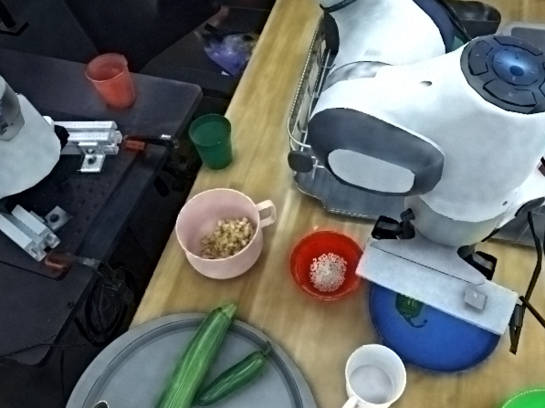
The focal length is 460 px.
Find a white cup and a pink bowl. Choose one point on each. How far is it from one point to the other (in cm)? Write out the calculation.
White cup: at (370, 389), depth ≈ 62.7 cm
Pink bowl: at (204, 221), depth ≈ 77.5 cm
Gap in the image plane ≈ 33.2 cm
Depth gap = 77.5 - 62.7 = 14.8 cm
Total distance = √(gap in the image plane² + depth gap²) = √(33.2² + 14.8²) = 36.3 cm
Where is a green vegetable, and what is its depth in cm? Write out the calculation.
Location: (213, 393)
Edge pixels: (197, 405), (267, 355)
Size in the image = √((267 - 197)² + (405 - 355)²) = 86 px
True size ≈ 11.4 cm
Depth = focal length · true size / size in the image = 460 · 11.4 / 86 = 61.0 cm
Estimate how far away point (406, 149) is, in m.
0.332
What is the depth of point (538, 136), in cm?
30.2
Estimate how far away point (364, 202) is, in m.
0.770
